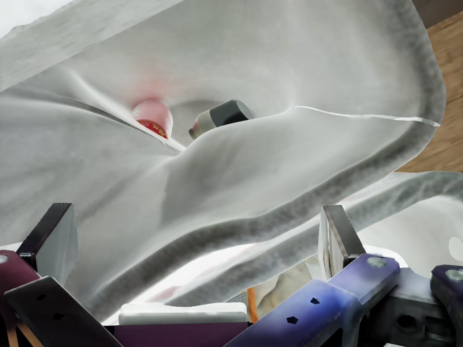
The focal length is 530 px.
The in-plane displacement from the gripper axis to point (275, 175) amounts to 5 cm right and 7 cm down.
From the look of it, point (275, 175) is 43 cm from the camera.
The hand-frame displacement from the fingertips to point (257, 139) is 4 cm right, 7 cm down and 31 cm forward.
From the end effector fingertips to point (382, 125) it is 23 cm.
